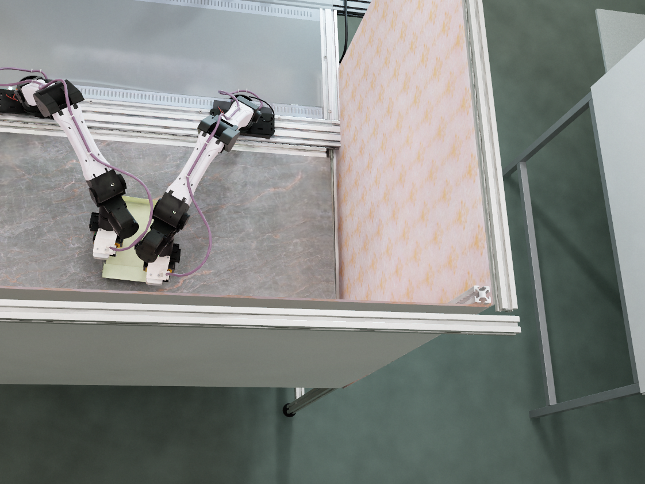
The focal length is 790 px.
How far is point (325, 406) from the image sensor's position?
3003mm

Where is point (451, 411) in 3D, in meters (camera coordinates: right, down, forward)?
(0.505, 0.664, 3.119)

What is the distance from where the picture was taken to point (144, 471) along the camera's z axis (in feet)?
9.093

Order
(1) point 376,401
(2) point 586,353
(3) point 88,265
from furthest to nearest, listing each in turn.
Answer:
1. (2) point 586,353
2. (1) point 376,401
3. (3) point 88,265

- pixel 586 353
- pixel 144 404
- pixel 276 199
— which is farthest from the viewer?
pixel 586 353

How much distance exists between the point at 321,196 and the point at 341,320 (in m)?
1.117

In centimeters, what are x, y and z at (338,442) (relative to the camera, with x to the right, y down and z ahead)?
(6.1, 74.9, 297.2)

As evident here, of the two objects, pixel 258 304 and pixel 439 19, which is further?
pixel 439 19

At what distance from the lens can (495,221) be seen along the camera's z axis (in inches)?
57.18

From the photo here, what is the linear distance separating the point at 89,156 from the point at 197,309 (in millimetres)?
804

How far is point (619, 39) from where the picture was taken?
290.9 cm

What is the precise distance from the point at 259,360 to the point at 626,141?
1.538m

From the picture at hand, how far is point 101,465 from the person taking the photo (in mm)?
2744

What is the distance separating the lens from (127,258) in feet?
7.130

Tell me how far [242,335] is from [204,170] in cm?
57.1

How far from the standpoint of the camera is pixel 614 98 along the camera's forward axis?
271.4 centimetres

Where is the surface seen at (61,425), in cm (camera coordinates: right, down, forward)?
(-91.3, 63.9, 275.3)

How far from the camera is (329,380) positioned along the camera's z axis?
2129mm

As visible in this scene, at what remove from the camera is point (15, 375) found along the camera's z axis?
76.40 inches

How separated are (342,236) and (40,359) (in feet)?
3.266

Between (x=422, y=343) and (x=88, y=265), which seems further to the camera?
(x=88, y=265)

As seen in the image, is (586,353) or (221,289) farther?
(586,353)

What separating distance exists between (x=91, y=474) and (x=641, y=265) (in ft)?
6.435
